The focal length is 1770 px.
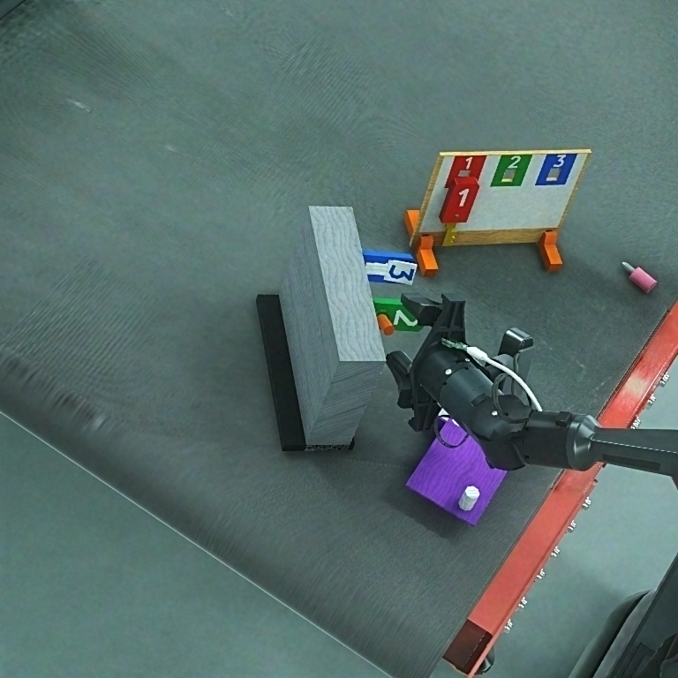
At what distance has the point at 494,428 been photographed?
1790mm

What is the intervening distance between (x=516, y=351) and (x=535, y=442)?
0.579ft

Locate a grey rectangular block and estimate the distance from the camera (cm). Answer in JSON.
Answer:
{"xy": [302, 334], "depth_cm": 203.8}

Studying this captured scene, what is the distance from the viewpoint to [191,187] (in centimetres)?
223.0

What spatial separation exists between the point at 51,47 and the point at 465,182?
584mm

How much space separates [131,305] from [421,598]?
0.49 m

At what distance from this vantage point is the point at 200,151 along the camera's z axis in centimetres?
227.0

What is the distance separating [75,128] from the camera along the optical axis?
7.361 ft

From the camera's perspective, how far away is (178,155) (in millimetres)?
2257

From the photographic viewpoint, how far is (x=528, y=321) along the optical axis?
87.69 inches

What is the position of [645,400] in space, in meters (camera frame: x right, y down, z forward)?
(0.381, 0.076, 2.200)

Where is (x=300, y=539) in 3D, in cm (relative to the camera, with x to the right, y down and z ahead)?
(-4.2, 22.2, 195.9)

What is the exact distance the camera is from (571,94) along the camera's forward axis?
8.200 ft

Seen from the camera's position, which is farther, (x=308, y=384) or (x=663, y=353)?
(x=663, y=353)

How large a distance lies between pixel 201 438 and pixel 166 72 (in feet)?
1.88

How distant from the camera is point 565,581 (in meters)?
2.96

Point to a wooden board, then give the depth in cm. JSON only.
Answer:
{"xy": [551, 198], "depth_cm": 224.4}

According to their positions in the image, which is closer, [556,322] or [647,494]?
[556,322]

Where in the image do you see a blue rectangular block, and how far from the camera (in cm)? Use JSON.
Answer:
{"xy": [387, 264], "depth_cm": 205.8}

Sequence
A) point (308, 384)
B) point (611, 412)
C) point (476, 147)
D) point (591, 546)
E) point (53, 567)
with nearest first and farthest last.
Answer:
1. point (308, 384)
2. point (611, 412)
3. point (476, 147)
4. point (53, 567)
5. point (591, 546)
